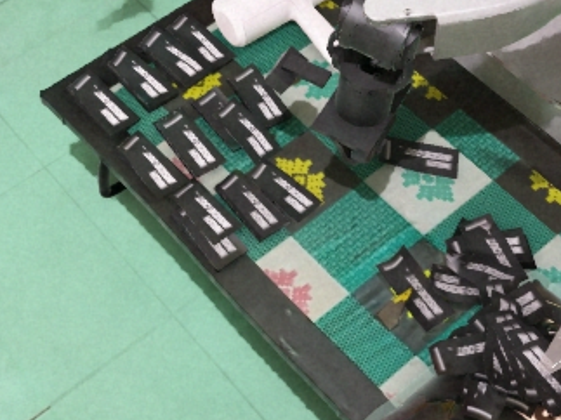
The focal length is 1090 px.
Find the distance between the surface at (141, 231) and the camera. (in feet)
4.9 ft
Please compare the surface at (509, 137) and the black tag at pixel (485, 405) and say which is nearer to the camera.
the black tag at pixel (485, 405)
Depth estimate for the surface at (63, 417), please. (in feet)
4.5 ft
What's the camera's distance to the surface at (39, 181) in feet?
5.0 ft
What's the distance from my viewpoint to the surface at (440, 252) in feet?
4.0 ft
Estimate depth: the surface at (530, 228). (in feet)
4.1 ft
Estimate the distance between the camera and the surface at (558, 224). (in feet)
4.1 ft
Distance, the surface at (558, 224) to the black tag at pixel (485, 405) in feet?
0.9 ft
